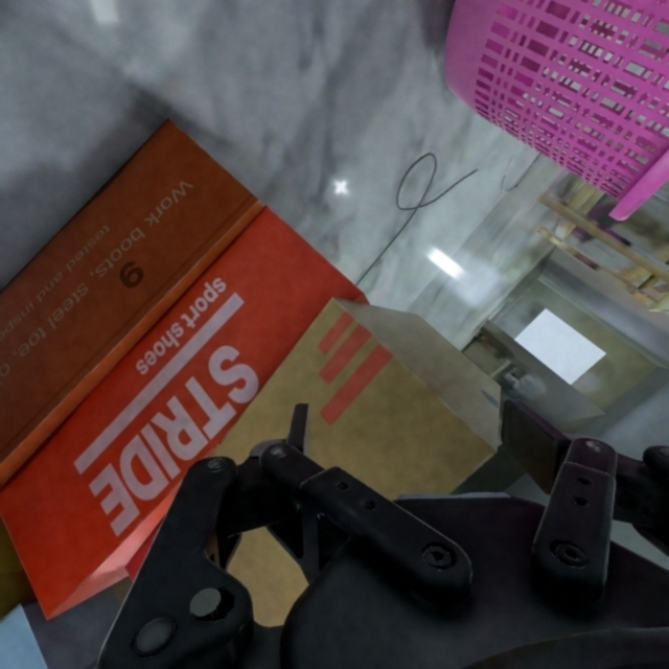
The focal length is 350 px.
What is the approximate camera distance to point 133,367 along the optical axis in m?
0.269

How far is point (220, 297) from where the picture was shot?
0.856 feet

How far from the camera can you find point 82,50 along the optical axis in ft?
0.774

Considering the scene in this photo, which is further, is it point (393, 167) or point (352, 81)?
point (393, 167)

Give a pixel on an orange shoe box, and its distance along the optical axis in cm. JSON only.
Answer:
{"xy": [245, 336], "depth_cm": 24.9}

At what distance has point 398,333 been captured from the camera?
0.238m

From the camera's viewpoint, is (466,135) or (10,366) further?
(466,135)

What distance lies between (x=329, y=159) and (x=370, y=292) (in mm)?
501

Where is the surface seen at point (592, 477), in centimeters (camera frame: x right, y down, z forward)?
(6.5, 3.6, 8.9)

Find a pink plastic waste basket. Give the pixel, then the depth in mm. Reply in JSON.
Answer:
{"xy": [516, 42], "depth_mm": 397}

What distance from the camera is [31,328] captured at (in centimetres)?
28.5

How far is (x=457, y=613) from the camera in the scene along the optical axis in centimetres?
6.2

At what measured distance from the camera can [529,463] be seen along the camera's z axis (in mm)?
135

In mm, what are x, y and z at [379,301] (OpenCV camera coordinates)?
(139, -100, 1068)

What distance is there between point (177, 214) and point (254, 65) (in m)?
0.168

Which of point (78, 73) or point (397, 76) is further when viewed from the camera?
point (397, 76)

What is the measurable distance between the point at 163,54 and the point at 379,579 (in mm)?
359

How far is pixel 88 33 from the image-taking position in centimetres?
23.3

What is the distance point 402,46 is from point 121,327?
0.456 m
